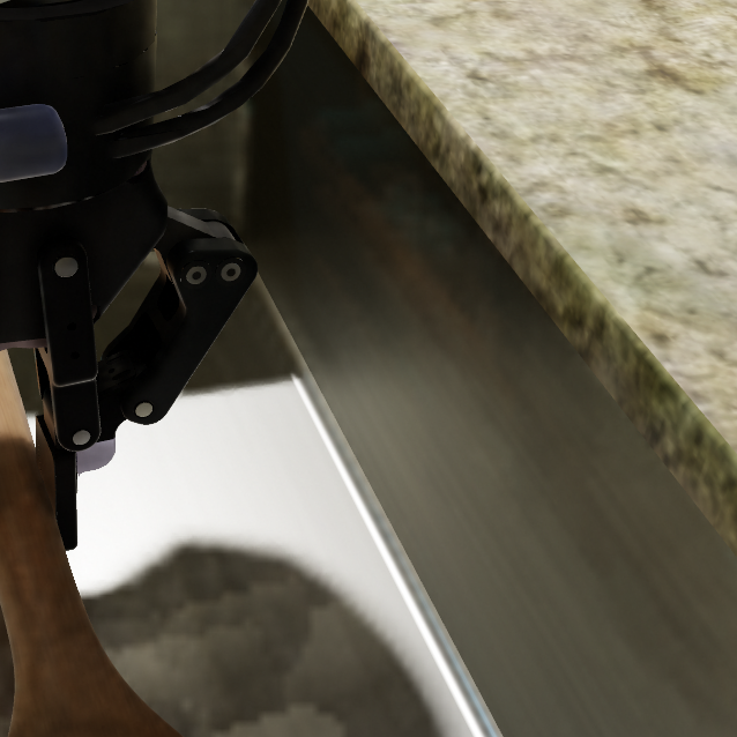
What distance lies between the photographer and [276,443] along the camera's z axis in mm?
489

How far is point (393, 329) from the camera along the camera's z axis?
0.43 m

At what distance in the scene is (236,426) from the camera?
49.4cm

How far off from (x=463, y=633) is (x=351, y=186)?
147 millimetres

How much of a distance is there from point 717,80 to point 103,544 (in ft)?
0.79

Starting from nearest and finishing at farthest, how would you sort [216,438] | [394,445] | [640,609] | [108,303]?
[640,609] < [108,303] < [394,445] < [216,438]

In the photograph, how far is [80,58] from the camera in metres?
0.30

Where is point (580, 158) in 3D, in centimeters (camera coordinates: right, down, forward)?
(5.6, -5.5, 35.9)

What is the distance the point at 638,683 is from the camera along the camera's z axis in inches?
12.43

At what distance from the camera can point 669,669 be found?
30.2cm

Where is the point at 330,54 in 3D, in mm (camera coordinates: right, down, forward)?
(-12, -102, 447)

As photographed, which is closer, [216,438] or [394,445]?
[394,445]

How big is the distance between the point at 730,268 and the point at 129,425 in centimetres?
24.1

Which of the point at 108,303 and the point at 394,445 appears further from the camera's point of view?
the point at 394,445

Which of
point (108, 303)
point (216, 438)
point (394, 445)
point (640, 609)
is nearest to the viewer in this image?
point (640, 609)

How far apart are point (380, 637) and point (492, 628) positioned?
0.157 feet

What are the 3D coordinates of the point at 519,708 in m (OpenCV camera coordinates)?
(0.042, 0.094, 0.379)

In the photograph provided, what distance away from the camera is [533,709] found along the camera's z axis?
37.0cm

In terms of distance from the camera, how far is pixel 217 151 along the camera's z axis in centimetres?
54.8

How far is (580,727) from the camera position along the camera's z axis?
346mm

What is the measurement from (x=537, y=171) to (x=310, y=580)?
0.525 ft

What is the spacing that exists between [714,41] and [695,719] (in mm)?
231
